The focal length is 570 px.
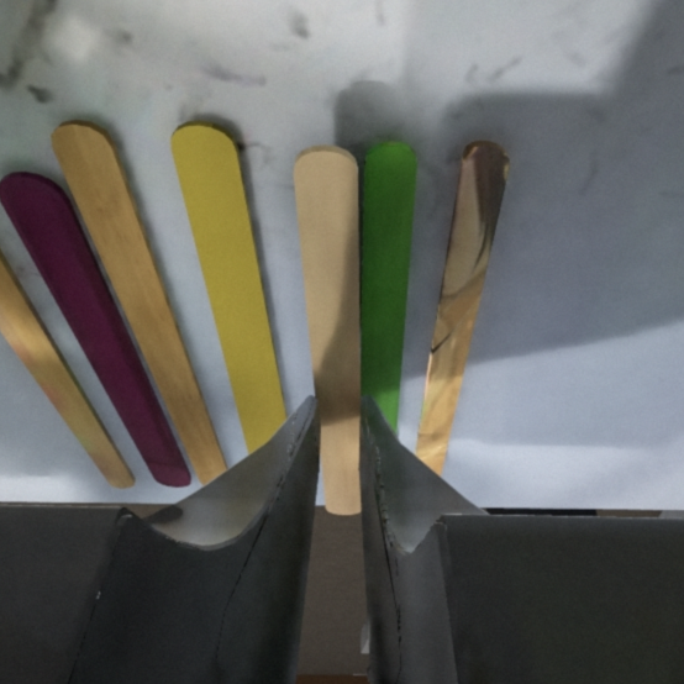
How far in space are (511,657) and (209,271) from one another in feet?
0.35

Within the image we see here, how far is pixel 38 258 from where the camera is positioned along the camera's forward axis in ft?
0.40

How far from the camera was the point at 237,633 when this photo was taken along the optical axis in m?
0.07

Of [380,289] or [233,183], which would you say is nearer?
[233,183]

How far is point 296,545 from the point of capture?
4.33 inches

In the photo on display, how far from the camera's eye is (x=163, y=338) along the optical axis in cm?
14.1

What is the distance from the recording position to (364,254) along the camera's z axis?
0.12 metres

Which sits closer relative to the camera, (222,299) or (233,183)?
(233,183)

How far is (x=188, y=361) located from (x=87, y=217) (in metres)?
0.05

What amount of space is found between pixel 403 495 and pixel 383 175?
0.06 meters

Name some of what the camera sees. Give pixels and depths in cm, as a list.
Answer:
- yellow popsicle stick [247, 356]: 14.5 cm
- long marbled stick [452, 340]: 13.9 cm
- green stick [396, 193]: 10.6 cm
- plain natural wood popsicle stick [96, 189]: 10.7 cm
- magenta stick [64, 252]: 12.0 cm

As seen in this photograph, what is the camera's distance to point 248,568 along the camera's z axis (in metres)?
0.07

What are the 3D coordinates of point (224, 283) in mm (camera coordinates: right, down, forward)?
(-26, -13, 125)

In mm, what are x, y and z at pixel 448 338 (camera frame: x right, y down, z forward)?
(26, -1, 138)

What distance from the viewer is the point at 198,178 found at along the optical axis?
104mm

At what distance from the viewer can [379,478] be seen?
0.09 meters

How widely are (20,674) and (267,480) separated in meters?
0.06
